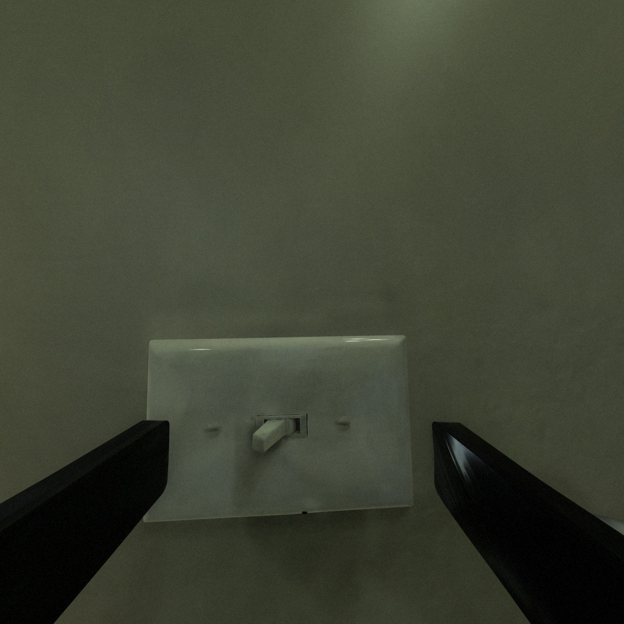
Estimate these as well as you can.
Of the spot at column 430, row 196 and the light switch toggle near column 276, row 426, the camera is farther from the spot at column 430, row 196.
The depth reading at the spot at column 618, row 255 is 10.6 centimeters.
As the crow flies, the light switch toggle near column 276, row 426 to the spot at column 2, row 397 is 12.9 centimeters.
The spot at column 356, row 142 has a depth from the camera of 10.3 centimeters.
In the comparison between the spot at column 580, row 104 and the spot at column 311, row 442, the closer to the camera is the spot at column 311, row 442.
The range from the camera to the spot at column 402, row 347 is 9.2 centimeters.
